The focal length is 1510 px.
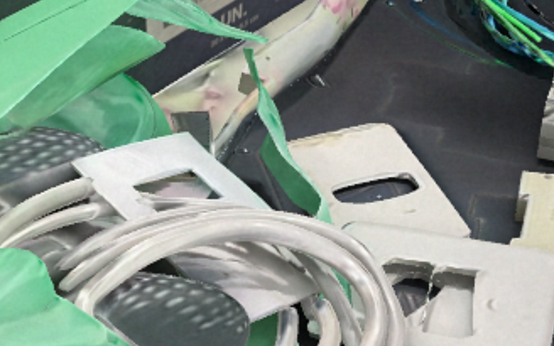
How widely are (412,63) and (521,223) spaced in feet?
0.523

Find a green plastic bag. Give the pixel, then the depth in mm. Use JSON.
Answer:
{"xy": [53, 56], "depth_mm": 610}

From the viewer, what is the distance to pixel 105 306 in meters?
0.671

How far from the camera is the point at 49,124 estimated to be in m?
0.778

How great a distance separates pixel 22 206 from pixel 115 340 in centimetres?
14.6

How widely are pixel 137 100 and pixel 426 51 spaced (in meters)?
0.227

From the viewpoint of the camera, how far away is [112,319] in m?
0.669

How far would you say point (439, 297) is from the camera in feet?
2.492

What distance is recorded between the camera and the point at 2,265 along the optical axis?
0.577 metres

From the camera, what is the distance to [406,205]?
811 millimetres

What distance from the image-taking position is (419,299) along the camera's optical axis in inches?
30.16

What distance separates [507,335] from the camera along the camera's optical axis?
0.726 meters

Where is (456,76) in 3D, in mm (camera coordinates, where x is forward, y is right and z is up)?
(923, 109, 58)

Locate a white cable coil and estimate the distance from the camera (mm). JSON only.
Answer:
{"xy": [279, 228], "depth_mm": 706}

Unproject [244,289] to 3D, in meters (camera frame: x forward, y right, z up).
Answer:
(0.714, -0.016, -0.055)
